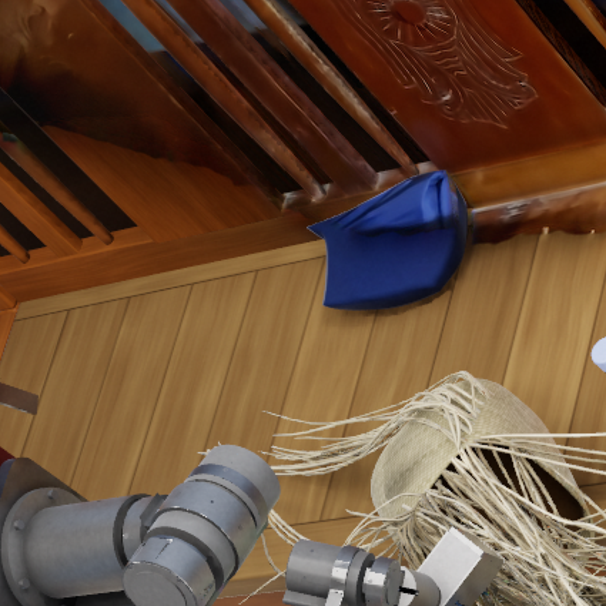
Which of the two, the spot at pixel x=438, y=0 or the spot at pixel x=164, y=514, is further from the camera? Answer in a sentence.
Given the spot at pixel x=438, y=0 and the spot at pixel x=164, y=514, the farther one from the lens is the spot at pixel x=438, y=0.

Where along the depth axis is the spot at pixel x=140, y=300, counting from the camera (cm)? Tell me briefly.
The depth of the spot at pixel x=140, y=300 is 398 cm.

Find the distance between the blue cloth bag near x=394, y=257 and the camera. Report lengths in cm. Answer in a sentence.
The blue cloth bag near x=394, y=257 lies at roughly 359 cm from the camera.

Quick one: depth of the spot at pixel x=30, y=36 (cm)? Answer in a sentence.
From the lens, the spot at pixel x=30, y=36 is about 364 cm away.

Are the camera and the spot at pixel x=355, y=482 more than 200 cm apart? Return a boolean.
true

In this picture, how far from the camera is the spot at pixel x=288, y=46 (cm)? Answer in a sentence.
From the viewpoint of this photo, the spot at pixel x=288, y=46 is 350 cm away.

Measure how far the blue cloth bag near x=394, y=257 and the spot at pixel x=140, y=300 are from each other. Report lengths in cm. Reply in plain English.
Straight-line distance, the blue cloth bag near x=394, y=257 to the spot at pixel x=140, y=300: 51 cm.

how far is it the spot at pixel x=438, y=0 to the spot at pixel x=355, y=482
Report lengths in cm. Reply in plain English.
Straight-line distance, the spot at pixel x=438, y=0 to the spot at pixel x=355, y=482: 58 cm.

